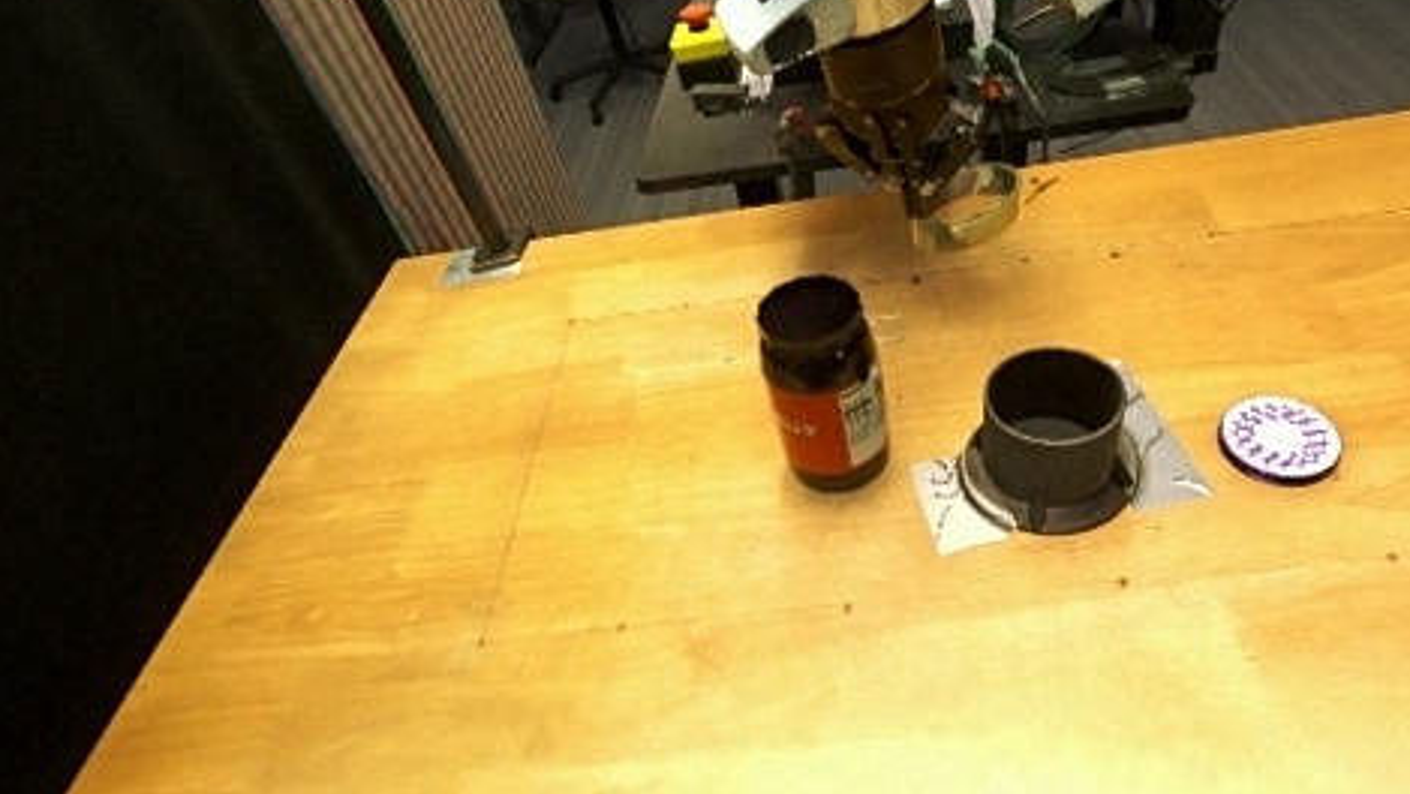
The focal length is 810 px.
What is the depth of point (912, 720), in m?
0.412
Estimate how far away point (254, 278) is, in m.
0.678
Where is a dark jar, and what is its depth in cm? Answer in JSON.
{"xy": [846, 380], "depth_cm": 45.3}
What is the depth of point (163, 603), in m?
0.559
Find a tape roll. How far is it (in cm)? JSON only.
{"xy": [963, 184], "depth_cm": 63.2}
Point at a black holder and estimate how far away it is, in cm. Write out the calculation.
Pixel: (1056, 416)
Opposite edges: (1041, 345), (1053, 534)
Apparent size = √((1053 − 1041)² + (534 − 345)²) = 189 px
Actual size ≈ 11.3 cm
Depth = focal length × actual size ÷ apparent size = 810 × 11.3 ÷ 189 = 48.4 cm
